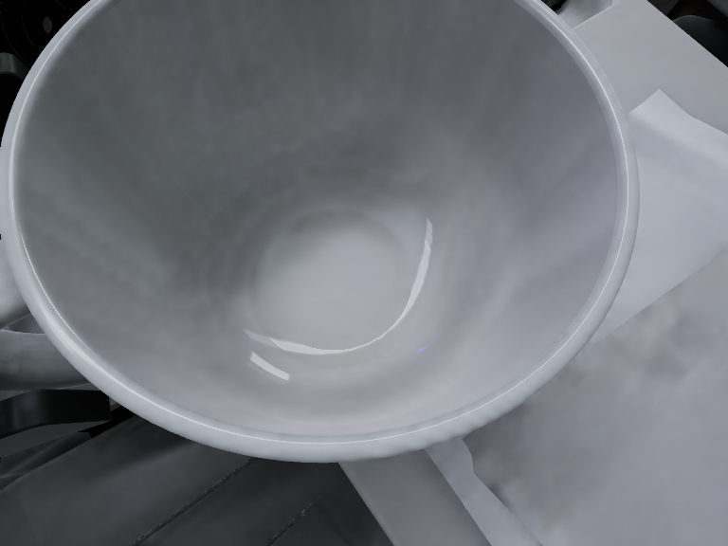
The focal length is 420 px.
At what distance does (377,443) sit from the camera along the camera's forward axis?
61 mm

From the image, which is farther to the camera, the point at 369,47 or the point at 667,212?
the point at 667,212

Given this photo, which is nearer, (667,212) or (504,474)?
(504,474)

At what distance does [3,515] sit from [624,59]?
1.171 ft

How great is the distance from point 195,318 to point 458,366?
0.085 m

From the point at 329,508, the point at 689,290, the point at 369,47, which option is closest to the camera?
the point at 369,47

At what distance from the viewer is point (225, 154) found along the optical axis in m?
0.147

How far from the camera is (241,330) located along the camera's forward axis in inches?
5.75

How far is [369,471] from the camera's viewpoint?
0.143 metres

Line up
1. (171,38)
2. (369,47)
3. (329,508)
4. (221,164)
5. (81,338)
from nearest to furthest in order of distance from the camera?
(81,338) → (171,38) → (369,47) → (221,164) → (329,508)

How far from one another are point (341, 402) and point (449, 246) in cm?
7.0

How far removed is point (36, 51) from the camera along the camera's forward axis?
0.939ft

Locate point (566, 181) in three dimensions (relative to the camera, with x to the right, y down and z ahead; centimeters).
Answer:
(4.9, -2.2, 10.1)

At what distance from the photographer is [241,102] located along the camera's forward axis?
0.137 metres

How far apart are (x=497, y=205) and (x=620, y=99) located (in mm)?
126

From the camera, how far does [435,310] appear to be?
15.3 cm

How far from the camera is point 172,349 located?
10.8cm

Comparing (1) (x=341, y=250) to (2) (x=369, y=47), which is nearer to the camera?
(2) (x=369, y=47)

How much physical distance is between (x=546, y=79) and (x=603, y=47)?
0.522 ft

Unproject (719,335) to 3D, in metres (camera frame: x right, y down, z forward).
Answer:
(0.142, 0.025, 0.167)

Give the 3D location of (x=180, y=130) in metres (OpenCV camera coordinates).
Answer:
(-0.055, -0.043, 0.125)

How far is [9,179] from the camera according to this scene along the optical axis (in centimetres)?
7.2

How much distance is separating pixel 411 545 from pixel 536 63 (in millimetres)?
146
